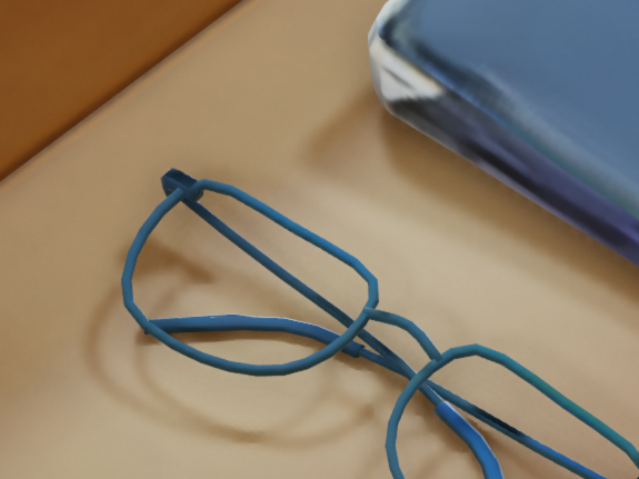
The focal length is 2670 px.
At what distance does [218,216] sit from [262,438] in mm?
65

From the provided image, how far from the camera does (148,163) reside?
0.619m

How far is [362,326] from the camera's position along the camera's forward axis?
564 mm

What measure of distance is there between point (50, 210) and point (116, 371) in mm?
52

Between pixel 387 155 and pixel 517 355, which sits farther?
pixel 387 155

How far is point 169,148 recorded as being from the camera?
0.623 m

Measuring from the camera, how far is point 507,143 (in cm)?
59.4

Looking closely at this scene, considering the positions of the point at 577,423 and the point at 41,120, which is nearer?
the point at 577,423

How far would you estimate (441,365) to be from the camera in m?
0.555

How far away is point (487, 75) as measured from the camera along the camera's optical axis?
598 mm

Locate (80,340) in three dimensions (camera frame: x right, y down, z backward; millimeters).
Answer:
(-52, 22, -584)

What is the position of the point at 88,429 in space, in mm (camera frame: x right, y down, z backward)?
(-49, 40, -567)

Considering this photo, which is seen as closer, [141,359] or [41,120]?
[141,359]

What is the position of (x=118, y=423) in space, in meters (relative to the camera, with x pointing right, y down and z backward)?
(-0.043, 0.039, -0.568)

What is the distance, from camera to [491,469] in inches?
21.71

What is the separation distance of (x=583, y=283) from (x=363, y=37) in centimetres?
9.4

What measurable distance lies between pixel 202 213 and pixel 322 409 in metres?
0.056

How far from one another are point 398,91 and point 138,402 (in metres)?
0.097

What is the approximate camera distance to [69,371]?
0.578 metres

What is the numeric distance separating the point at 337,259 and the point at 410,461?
0.059 m

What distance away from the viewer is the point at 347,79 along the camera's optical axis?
63.5 centimetres
